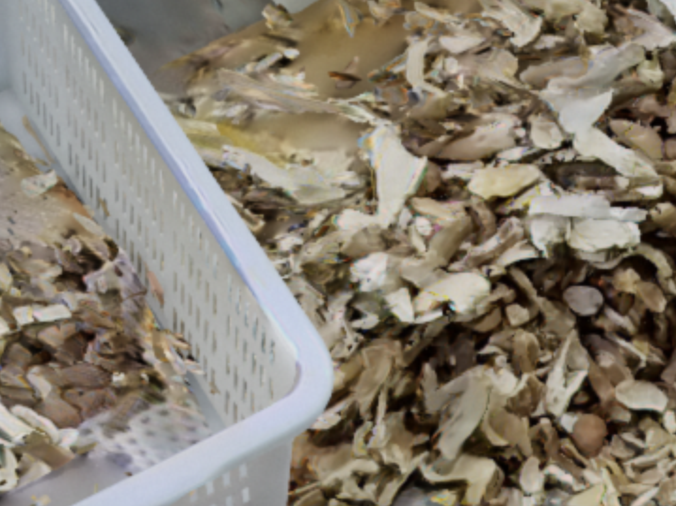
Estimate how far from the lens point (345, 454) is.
Approx. 1.91 metres
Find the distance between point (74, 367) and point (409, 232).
Approx. 0.26 metres
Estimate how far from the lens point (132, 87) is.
Approx. 1.90 metres
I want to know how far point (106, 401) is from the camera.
Approx. 1.96 metres
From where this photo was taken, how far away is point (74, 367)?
Approx. 1.97 metres
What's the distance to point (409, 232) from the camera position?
Approx. 1.88 metres
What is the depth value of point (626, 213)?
Approx. 1.86 metres
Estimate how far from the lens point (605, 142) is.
Approx. 1.88 metres
